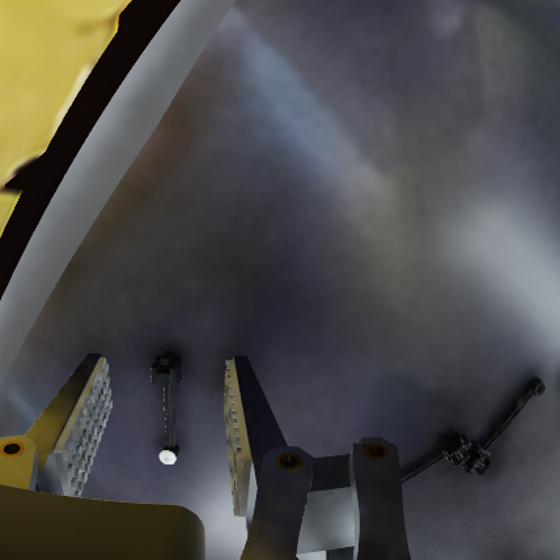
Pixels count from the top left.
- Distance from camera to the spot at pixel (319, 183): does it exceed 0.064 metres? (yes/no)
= yes
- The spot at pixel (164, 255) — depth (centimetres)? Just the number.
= 14.0
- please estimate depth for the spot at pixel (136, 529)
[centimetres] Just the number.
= 2.5
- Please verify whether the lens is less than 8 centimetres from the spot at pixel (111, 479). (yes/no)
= no
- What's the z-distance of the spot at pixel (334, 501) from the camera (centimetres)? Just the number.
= 7.9
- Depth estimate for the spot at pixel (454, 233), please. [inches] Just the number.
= 5.4
